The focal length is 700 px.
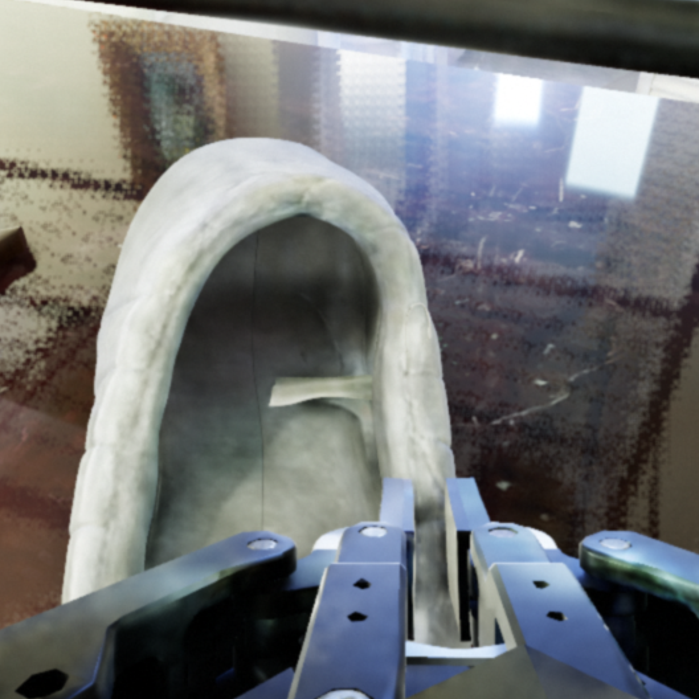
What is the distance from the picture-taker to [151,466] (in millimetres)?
178

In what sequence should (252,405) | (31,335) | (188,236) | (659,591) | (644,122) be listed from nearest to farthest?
(659,591) → (188,236) → (252,405) → (31,335) → (644,122)

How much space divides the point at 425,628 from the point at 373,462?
5.8 cm

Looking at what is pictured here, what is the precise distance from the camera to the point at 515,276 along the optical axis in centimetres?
29.9

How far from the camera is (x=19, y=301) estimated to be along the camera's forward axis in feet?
0.981

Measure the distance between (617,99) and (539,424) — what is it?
276mm

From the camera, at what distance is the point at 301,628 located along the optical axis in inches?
4.80

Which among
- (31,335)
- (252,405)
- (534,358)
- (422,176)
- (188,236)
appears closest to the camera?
(188,236)

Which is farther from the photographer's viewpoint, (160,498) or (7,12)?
(7,12)

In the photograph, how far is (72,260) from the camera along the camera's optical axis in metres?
0.318

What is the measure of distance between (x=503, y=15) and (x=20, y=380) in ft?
0.716

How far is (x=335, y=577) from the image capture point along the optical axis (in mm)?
100

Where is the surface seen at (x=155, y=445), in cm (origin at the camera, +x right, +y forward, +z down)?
(-4.8, 18.0, 2.3)

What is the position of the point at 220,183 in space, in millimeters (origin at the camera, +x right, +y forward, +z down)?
(-36, 197, -47)

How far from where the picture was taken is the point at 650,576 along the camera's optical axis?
0.109 metres

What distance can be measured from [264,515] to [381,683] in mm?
116

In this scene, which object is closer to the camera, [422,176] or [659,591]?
[659,591]

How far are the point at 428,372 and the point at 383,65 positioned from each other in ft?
1.127

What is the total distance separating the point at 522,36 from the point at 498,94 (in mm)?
329

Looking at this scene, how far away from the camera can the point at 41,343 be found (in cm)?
28.0

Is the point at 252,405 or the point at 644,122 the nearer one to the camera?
the point at 252,405

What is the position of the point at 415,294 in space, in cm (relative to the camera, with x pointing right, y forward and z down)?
(1.8, 19.0, -1.5)

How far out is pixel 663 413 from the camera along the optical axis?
0.241 m
